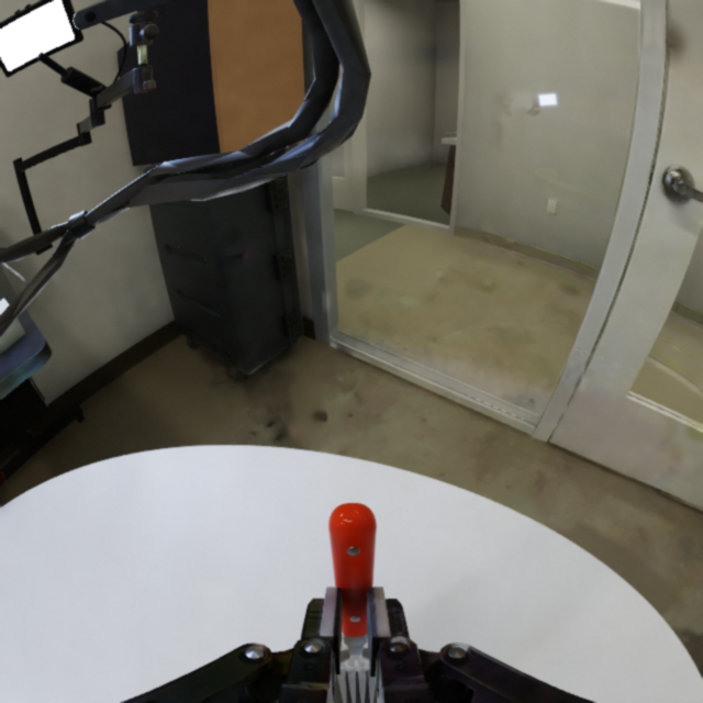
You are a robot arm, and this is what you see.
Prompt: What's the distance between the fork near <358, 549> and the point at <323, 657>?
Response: 4.4 centimetres

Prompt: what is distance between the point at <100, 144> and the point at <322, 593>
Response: 167.7 centimetres

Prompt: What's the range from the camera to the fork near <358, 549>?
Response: 11.8 centimetres

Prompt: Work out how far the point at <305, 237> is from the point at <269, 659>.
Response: 147.8 centimetres

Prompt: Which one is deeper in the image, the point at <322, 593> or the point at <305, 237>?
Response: the point at <305, 237>

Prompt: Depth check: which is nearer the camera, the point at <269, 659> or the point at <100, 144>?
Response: the point at <269, 659>

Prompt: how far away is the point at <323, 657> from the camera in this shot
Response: 8.1 centimetres

